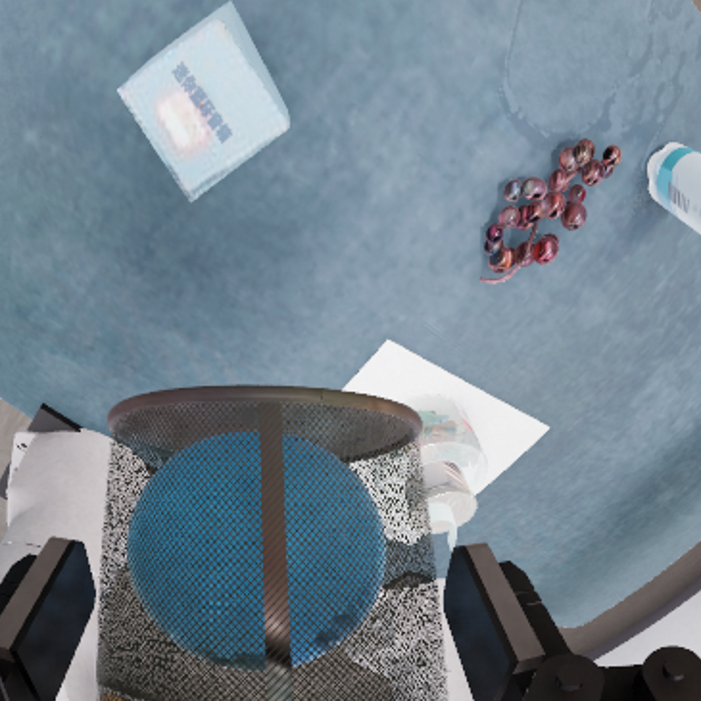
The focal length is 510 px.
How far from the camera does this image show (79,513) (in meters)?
0.410

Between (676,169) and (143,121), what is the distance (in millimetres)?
387

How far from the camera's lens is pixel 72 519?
40.1 centimetres

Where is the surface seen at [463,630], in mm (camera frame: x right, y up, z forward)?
(25, -62, 100)

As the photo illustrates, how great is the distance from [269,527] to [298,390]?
0.090 ft

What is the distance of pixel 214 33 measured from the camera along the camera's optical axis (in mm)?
220

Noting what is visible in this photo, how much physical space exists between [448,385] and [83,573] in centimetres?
40.3

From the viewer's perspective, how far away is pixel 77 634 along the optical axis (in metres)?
0.093

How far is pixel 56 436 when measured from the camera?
0.460m

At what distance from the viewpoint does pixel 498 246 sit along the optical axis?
0.385m

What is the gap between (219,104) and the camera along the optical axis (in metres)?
0.242

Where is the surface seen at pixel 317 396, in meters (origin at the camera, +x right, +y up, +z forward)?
(-0.006, -0.009, 0.103)

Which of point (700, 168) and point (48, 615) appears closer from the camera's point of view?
point (48, 615)

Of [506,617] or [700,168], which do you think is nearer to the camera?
[506,617]

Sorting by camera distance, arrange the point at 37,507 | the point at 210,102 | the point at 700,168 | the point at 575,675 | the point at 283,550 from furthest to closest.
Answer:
1. the point at 37,507
2. the point at 700,168
3. the point at 210,102
4. the point at 283,550
5. the point at 575,675

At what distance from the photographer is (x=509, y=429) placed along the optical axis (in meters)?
0.521

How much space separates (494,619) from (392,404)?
51mm
